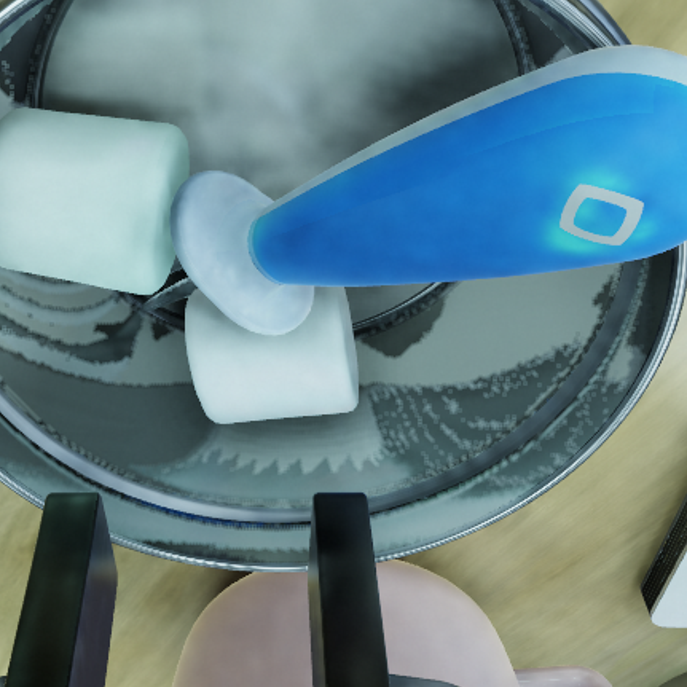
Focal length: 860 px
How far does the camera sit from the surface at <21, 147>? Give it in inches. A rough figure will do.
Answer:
Approximately 5 in
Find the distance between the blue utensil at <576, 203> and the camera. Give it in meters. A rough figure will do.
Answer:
Approximately 0.09 m
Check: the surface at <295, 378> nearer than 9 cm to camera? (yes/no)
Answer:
No
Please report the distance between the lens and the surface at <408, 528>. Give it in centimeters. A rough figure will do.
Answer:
Approximately 16 cm
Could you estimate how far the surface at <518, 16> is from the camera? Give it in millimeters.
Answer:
Approximately 156 mm
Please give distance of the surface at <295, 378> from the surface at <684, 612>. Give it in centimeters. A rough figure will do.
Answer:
Approximately 21 cm
